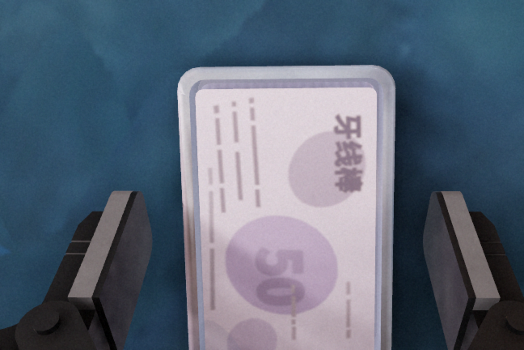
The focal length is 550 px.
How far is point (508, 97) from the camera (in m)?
0.17
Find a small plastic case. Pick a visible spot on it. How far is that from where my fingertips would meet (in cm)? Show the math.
Where the fingertips would meet: pixel (287, 208), depth ~ 15.2 cm
Small plastic case: pixel (287, 210), depth ~ 14.8 cm
Forward = object depth - fingertip depth = 14.8 - 15.2 = -0.4 cm
Right of the fingertips ~ 0.0 cm
Down from the fingertips ~ 0.0 cm
Distance = sqrt(forward**2 + right**2 + down**2) = sqrt((-0.4)**2 + 0.0**2 + 0.0**2) = 0.4 cm
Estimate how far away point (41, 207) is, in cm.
17.3
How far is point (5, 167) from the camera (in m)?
0.17
